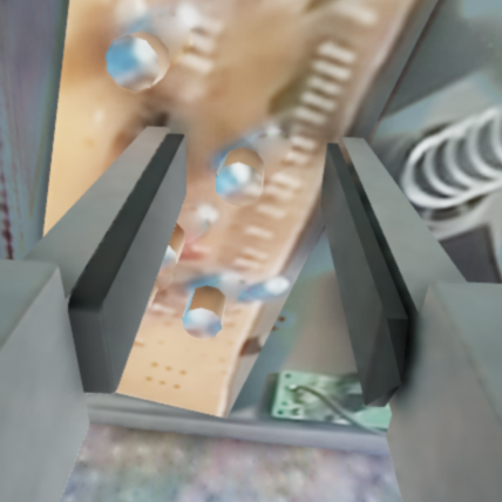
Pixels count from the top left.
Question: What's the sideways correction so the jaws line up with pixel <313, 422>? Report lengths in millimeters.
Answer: To line the gripper up with pixel <313, 422>, it needs to move 16 millimeters right.

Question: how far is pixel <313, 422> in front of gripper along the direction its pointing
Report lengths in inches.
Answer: Depth-wise, along the approach, pixel <313, 422> lies in front of the fingers by 0.4 inches.

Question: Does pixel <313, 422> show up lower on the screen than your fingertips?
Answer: Yes.

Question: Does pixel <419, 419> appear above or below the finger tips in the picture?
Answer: Pixel <419, 419> appears below the finger tips in the picture.

